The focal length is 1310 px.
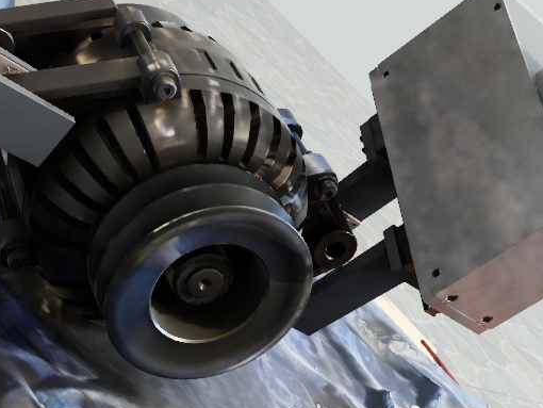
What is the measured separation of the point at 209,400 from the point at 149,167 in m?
0.143

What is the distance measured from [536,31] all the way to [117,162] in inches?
8.72

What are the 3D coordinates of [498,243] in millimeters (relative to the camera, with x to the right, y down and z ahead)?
(98, 17, 562)

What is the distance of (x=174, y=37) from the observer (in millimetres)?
608

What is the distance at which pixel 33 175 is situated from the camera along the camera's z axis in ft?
1.881

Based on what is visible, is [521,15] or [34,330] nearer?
[34,330]

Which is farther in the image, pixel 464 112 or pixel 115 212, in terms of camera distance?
pixel 464 112

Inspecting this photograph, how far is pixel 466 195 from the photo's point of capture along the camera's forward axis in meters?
0.588

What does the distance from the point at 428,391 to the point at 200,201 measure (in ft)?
1.169

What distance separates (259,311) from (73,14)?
0.528ft

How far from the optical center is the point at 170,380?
63.2 cm

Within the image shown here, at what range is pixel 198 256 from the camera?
55.8cm

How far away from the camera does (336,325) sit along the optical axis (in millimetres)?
847

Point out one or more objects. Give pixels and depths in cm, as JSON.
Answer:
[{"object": "alternator", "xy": [201, 247], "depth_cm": 56.3}]

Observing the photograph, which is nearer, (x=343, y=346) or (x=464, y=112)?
(x=464, y=112)

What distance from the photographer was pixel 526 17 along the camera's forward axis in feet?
2.098

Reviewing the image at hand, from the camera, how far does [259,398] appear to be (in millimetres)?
684

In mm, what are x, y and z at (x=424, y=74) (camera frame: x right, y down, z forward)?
(75, -64, 643)
